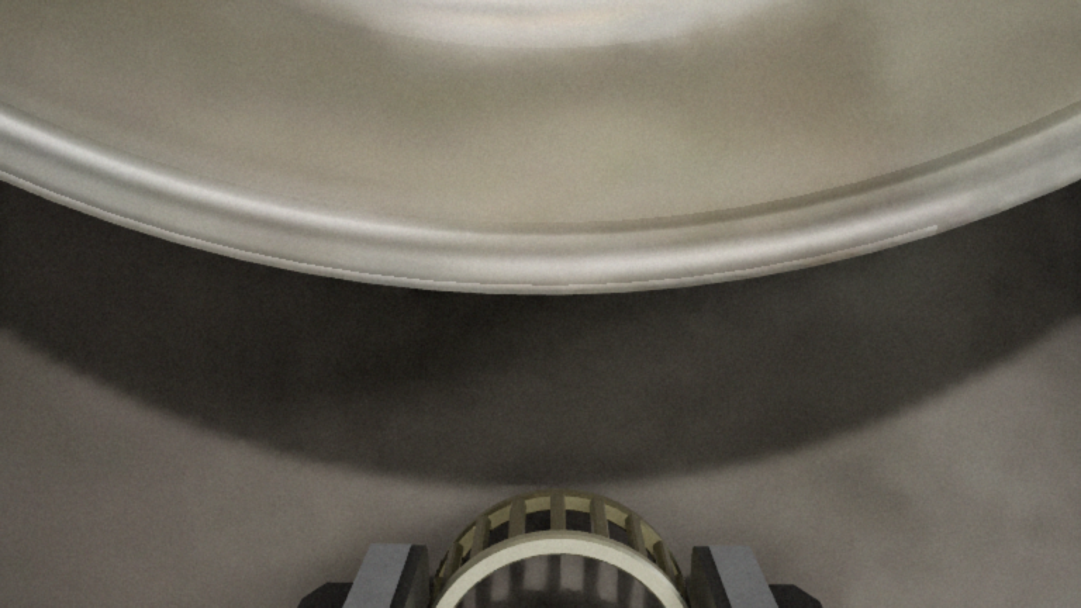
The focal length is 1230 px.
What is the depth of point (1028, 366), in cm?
16.2
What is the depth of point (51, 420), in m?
0.162
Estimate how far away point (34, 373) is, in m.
0.161
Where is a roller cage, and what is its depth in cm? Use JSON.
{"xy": [553, 542], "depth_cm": 14.0}
